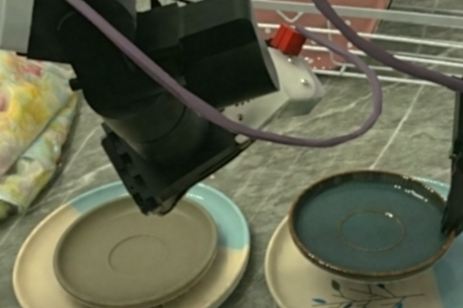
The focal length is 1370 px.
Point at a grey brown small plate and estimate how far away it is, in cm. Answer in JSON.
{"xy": [132, 246], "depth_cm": 121.0}
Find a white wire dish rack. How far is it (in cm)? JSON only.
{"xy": [377, 14], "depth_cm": 131.4}
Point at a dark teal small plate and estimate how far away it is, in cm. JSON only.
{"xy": [402, 218], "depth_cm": 117.5}
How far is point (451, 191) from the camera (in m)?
1.117
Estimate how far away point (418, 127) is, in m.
1.345
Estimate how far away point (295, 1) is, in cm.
140.2
